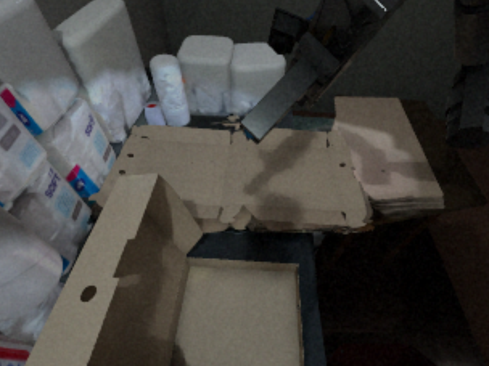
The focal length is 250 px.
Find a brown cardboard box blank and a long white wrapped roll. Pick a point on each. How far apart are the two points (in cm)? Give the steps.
Brown cardboard box blank: pixel (201, 167), depth ≈ 70.7 cm
Long white wrapped roll: pixel (174, 95), depth ≈ 77.2 cm
Difference in the image plane ≈ 25.0 cm
Depth difference = 77.2 - 70.7 = 6.5 cm
Distance = √(difference in the image plane² + depth difference²) = √(25.0² + 6.5²) = 25.8 cm
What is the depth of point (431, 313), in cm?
150.1
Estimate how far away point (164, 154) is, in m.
0.729
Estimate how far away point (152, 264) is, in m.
0.411
